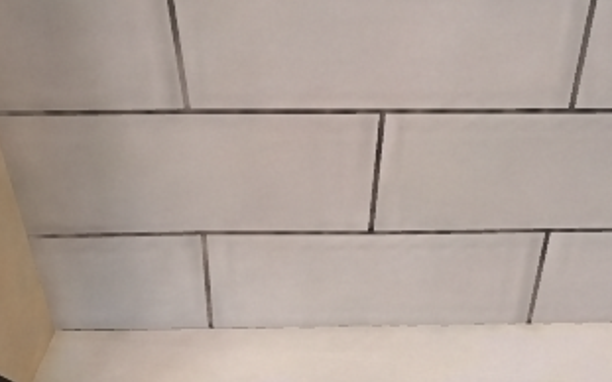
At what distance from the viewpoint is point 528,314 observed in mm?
204

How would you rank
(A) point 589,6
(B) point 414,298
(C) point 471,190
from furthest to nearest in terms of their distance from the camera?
(B) point 414,298 → (C) point 471,190 → (A) point 589,6

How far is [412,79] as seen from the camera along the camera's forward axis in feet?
0.542

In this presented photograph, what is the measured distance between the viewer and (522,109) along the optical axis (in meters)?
0.168

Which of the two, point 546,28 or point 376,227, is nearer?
point 546,28

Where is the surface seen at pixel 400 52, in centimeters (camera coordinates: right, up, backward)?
(2.3, 3.4, -16.2)

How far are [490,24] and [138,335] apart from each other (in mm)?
137

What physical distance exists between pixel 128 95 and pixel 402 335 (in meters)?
0.106

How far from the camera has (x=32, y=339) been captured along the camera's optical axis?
0.639 ft

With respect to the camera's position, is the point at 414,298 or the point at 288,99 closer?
the point at 288,99

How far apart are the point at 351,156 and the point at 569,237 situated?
2.71 inches

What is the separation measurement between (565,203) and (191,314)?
11.6cm

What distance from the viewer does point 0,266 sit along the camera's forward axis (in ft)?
0.580

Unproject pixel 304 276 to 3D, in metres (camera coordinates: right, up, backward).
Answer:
(0.000, -0.026, -0.198)

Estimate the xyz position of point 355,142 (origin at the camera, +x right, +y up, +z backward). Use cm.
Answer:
(1.3, 1.3, -17.5)

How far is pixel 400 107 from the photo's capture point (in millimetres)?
169

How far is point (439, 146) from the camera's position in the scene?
0.175m

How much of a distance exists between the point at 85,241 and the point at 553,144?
0.435 feet

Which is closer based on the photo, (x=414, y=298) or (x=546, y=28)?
(x=546, y=28)

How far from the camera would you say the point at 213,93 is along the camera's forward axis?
16.9 cm

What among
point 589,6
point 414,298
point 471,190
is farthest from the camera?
point 414,298

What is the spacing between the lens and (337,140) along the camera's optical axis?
0.175 metres

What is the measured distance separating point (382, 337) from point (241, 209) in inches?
2.36
